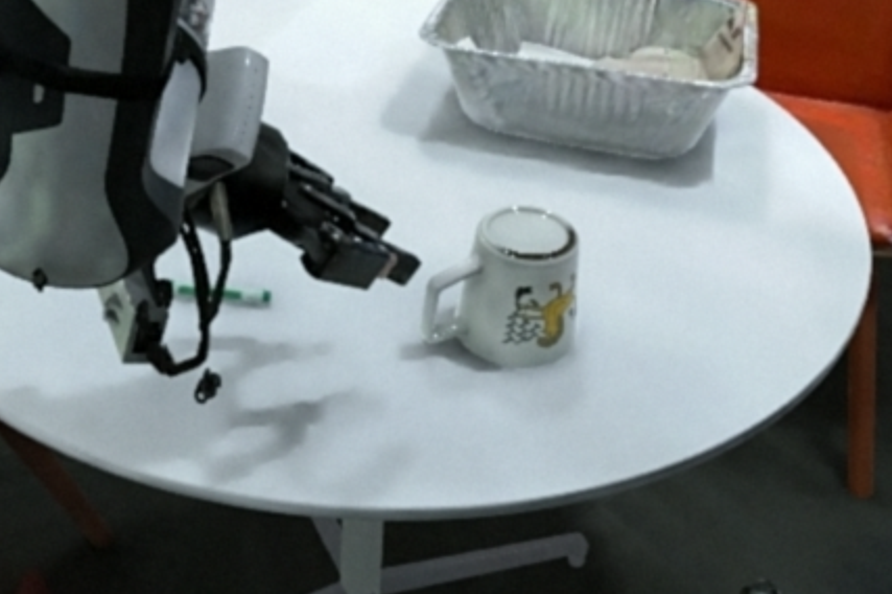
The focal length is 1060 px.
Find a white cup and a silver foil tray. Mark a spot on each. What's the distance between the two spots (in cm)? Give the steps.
White cup: at (521, 316), depth ≈ 75.4 cm
Silver foil tray: at (613, 21), depth ≈ 120.0 cm
Gap in the image plane ≈ 31.6 cm
Depth gap = 120.0 − 75.4 = 44.6 cm
Straight-line distance = √(gap in the image plane² + depth gap²) = √(31.6² + 44.6²) = 54.7 cm
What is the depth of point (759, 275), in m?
0.892
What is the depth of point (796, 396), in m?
0.765
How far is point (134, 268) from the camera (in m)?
0.454
